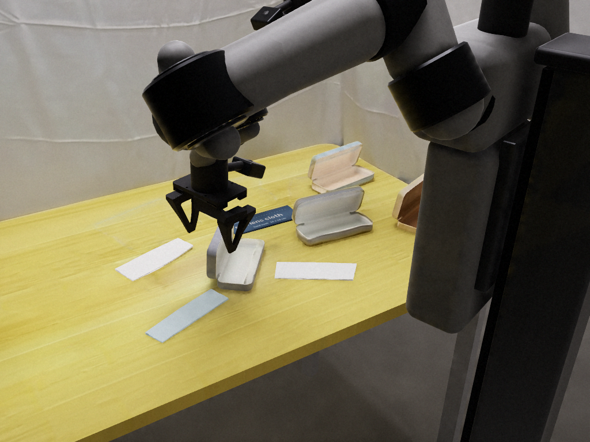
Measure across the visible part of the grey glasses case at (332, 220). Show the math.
Physical size ≈ 9.8 cm
Opposite edges: (325, 192), (337, 239)
Apparent size = √((337 − 325)² + (239 − 192)²) = 49 px
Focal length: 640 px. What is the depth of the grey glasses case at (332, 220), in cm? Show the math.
Depth = focal length × physical size ÷ apparent size = 640 × 9.8 ÷ 49 = 128.0 cm
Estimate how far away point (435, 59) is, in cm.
65.5
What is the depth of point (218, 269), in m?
1.154
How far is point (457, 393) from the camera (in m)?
1.439
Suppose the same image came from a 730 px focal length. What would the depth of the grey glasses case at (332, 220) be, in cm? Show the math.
Depth = focal length × physical size ÷ apparent size = 730 × 9.8 ÷ 49 = 146.0 cm
